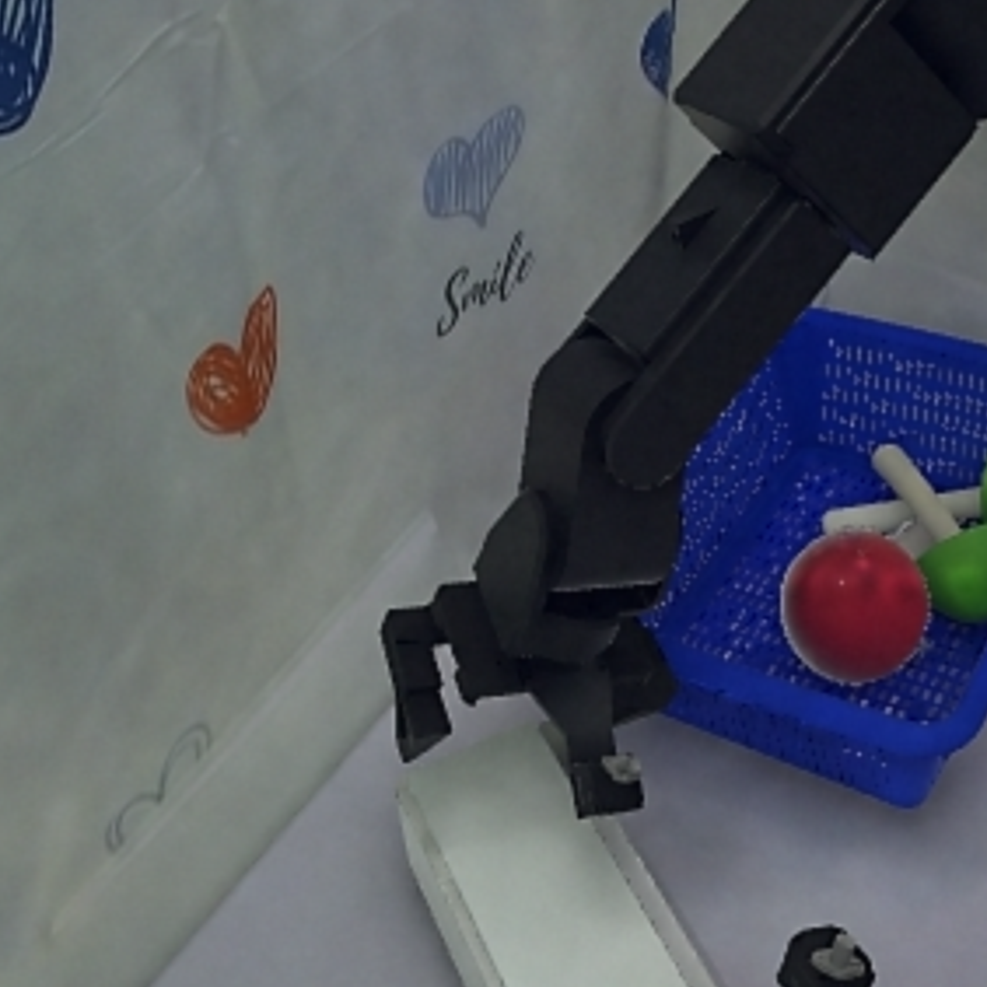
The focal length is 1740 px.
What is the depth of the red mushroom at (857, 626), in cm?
101.5
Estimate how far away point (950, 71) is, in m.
0.799
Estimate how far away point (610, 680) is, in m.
0.866
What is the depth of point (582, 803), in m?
0.811
